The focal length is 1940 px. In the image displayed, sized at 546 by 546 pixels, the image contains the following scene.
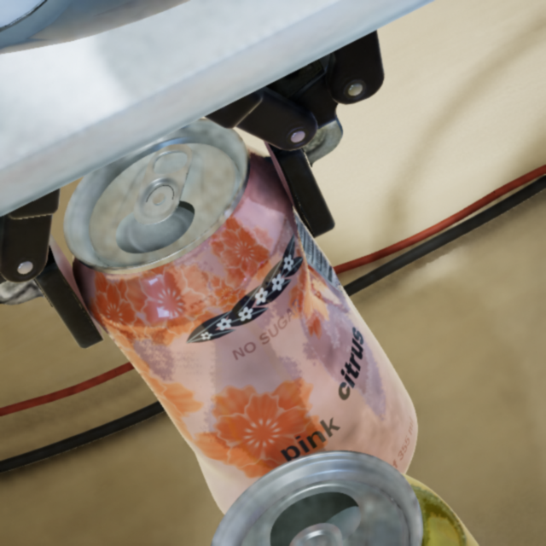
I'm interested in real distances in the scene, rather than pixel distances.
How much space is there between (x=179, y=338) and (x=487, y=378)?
0.536 ft

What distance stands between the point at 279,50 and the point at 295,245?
0.564 feet

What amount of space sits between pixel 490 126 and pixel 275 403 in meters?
0.233

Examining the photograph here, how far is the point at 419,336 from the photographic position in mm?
656

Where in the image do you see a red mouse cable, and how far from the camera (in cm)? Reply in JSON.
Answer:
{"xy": [539, 171], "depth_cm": 67.7}

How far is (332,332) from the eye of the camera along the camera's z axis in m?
0.529

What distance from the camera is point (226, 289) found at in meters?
0.494

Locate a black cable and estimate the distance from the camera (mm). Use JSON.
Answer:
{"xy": [361, 285], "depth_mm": 672}

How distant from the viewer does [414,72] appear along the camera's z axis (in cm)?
75.5

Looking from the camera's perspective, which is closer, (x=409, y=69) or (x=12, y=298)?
(x=12, y=298)

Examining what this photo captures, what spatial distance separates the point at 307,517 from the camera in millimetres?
486

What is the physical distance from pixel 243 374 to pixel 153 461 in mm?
153

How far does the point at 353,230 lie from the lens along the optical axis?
2.308 ft

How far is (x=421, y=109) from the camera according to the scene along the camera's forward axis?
0.738 m

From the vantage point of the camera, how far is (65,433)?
68.0cm

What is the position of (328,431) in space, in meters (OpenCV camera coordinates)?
(0.015, 0.043, 0.530)

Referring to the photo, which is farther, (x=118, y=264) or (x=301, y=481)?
(x=118, y=264)

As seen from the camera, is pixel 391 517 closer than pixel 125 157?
Yes

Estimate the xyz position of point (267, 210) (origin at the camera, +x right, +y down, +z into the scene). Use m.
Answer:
(-0.001, -0.016, 0.501)
